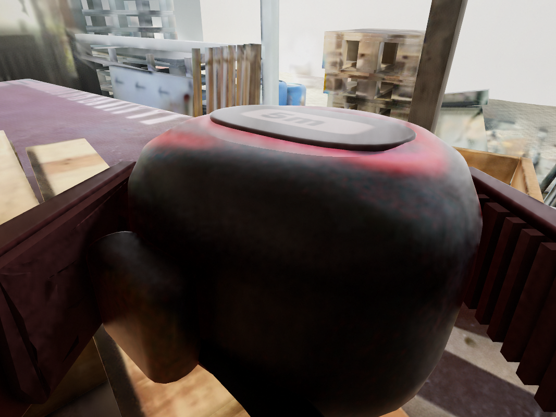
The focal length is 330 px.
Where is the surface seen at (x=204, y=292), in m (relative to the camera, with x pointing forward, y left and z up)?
(0.049, 0.011, -0.012)

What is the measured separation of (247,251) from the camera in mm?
43

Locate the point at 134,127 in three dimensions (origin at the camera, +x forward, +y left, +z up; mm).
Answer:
(939, 406, 228)

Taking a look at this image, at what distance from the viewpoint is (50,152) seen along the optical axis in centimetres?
52.3

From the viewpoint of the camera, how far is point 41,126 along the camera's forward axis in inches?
36.96

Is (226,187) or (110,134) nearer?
(226,187)

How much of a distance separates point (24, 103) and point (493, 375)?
4.865 feet

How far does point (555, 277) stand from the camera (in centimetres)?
4.3

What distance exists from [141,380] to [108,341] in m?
0.042

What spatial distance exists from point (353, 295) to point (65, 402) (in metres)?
0.333

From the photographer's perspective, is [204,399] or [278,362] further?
[204,399]

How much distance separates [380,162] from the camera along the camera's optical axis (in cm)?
4.9

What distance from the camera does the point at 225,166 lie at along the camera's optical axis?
50 mm

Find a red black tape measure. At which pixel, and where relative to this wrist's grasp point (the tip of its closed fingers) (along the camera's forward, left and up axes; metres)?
(293, 281), offset (-0.038, 0.002, -0.009)

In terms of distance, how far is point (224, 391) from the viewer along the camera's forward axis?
0.191m

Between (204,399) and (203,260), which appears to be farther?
(204,399)

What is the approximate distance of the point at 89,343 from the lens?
266mm

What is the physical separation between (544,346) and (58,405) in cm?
34.2
